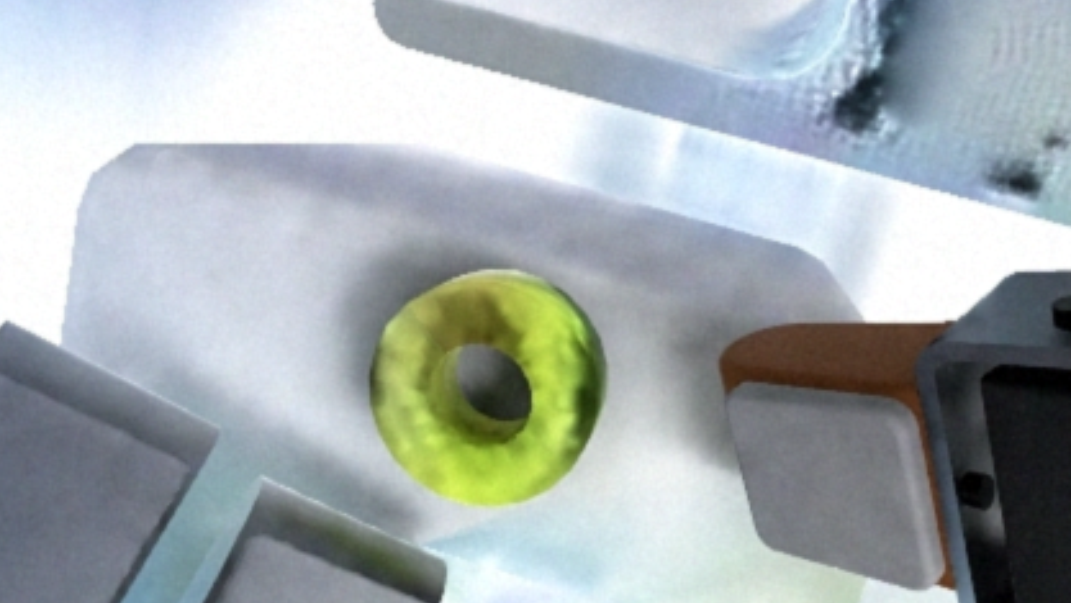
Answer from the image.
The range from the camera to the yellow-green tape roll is 11.7 centimeters.
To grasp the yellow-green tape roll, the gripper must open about 3.3 centimeters.
